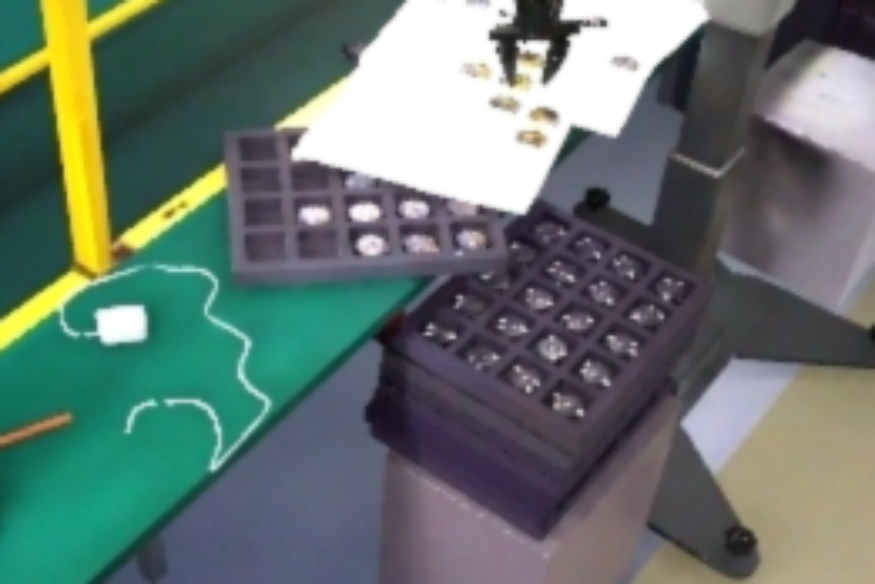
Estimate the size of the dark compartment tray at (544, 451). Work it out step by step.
True span ≈ 49.7 cm
Opposite edges: (452, 489), (612, 235)
Span in pixels = sqrt((612 - 452)^2 + (489 - 235)^2) = 300 px
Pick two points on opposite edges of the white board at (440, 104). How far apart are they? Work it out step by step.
True span ≈ 38.4 cm
Opposite edges: (345, 81), (565, 136)
Span in pixels = sqrt((565 - 345)^2 + (136 - 81)^2) = 227 px
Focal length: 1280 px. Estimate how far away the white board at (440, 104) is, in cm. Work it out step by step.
Depth = focal length * true span / span in pixels = 1280 * 38.4 / 227 = 216.5 cm
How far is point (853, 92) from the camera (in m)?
2.995
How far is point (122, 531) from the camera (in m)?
1.580
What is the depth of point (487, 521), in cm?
203.5
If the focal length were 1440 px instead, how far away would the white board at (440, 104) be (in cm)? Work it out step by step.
Depth = focal length * true span / span in pixels = 1440 * 38.4 / 227 = 243.6 cm
